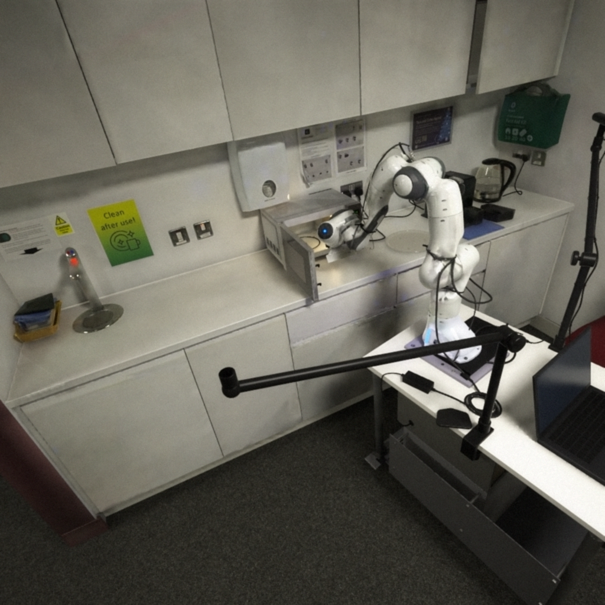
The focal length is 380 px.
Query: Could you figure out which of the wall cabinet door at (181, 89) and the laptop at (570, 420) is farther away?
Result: the wall cabinet door
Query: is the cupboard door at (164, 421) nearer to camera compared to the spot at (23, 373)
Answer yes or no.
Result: no
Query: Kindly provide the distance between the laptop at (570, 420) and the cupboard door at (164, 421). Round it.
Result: approximately 153cm
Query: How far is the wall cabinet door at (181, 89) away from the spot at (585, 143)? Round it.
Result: approximately 207cm
